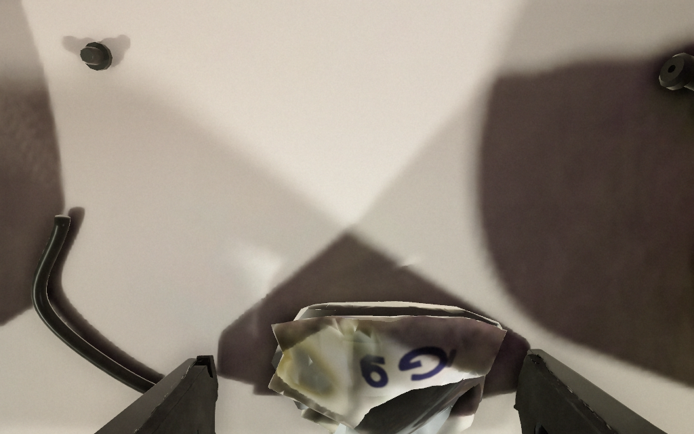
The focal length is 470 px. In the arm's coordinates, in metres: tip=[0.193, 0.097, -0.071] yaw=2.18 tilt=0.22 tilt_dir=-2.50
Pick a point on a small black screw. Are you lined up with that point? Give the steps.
Small black screw: pixel (97, 52)
Going straight down, the gripper lands at: (364, 365)
Offset right in the picture ≈ -0.047 m
Offset up in the picture ≈ 0.066 m
Picture right, in the arm's axes = (cos(yaw), sin(yaw)) = (cos(2.18), sin(2.18)) = (-0.572, 0.820)
Picture up, in the arm's axes = (-sin(yaw), cos(yaw)) = (-0.820, -0.572)
Move = offset right × picture right + offset up × picture up = -0.047 × (-0.572, 0.820) + 0.066 × (-0.820, -0.572) = (-0.027, -0.076) m
Target = tip + move = (0.193, 0.097) + (-0.027, -0.076) = (0.166, 0.021) m
Distance to move = √((-0.027)² + (-0.076)²) = 0.081 m
Lined up (within 0.02 m)? 0.081 ≥ 0.02, so no
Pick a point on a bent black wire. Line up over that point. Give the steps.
Bent black wire: pixel (48, 318)
Going straight down, the gripper lands at: (364, 365)
Offset right in the picture ≈ -0.067 m
Offset up in the picture ≈ 0.013 m
Picture right, in the arm's axes = (cos(yaw), sin(yaw)) = (cos(2.18), sin(2.18)) = (-0.572, 0.820)
Picture up, in the arm's axes = (-sin(yaw), cos(yaw)) = (-0.820, -0.572)
Move = offset right × picture right + offset up × picture up = -0.067 × (-0.572, 0.820) + 0.013 × (-0.820, -0.572) = (0.028, -0.062) m
Target = tip + move = (0.193, 0.097) + (0.028, -0.062) = (0.221, 0.035) m
Distance to move = √(0.028² + (-0.062)²) = 0.068 m
Lined up to begin with (within 0.02 m)? 0.068 ≥ 0.02, so no
